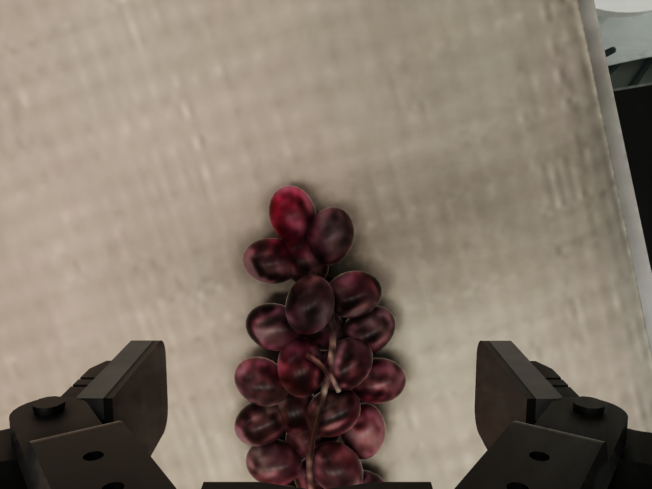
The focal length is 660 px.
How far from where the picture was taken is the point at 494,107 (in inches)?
9.43

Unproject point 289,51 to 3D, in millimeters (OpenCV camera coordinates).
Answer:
(-13, -69, 236)

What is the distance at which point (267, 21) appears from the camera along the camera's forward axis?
235 millimetres

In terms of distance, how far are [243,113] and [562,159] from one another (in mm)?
119

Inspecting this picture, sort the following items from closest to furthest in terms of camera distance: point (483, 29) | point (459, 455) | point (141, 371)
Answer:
point (141, 371) → point (483, 29) → point (459, 455)

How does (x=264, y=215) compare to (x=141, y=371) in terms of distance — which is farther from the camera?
(x=264, y=215)

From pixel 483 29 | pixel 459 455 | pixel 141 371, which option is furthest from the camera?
pixel 459 455

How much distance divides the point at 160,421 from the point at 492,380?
74 mm

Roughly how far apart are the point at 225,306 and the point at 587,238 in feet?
0.46

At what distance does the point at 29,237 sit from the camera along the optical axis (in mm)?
247

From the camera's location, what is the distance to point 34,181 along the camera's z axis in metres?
0.24

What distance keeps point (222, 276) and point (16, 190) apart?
82 mm

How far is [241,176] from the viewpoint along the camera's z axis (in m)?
0.24

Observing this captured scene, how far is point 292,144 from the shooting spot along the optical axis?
242 millimetres

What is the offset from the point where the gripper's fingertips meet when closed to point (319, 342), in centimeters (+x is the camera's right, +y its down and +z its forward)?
(-0.1, 0.3, 8.1)

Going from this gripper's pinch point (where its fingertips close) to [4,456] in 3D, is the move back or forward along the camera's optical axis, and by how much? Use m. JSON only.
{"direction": "back", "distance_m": 0.052}

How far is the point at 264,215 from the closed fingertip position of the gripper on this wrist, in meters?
0.10

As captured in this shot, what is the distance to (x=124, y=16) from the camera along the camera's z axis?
0.770ft

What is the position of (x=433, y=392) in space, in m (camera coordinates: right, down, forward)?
(0.042, 0.058, 0.257)

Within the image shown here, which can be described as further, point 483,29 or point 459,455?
point 459,455

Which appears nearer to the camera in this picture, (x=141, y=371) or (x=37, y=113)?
(x=141, y=371)

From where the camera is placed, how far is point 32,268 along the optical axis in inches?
9.81

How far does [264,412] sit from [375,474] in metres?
0.05

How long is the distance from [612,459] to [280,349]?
152mm

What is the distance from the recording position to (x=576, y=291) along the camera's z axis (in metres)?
0.25

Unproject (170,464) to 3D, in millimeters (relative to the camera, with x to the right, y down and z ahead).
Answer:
(-62, 88, 262)

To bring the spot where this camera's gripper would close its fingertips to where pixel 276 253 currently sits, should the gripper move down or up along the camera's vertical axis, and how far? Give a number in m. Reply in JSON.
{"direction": "up", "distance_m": 0.028}
